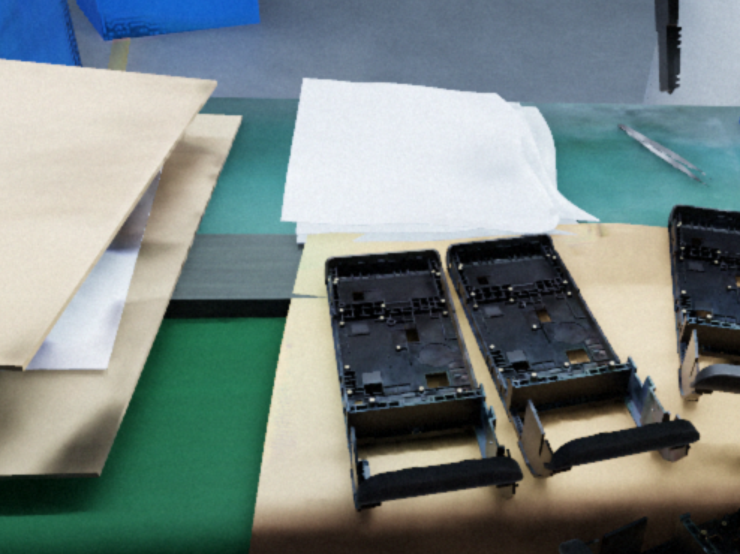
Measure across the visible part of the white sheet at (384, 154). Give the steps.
Physical span ≈ 18.7 cm
Opposite edges: (290, 149), (526, 163)
Apparent span = √((526 - 290)² + (163 - 149)²) = 236 px
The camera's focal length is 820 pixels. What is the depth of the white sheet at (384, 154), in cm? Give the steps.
Distance = focal length × physical span / apparent span = 820 × 18.7 / 236 = 65.0 cm
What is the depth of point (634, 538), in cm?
37.7
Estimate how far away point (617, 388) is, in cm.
47.8
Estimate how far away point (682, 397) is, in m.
0.478
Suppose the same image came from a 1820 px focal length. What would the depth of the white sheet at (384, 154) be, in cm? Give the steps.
Distance = focal length × physical span / apparent span = 1820 × 18.7 / 236 = 144.2 cm
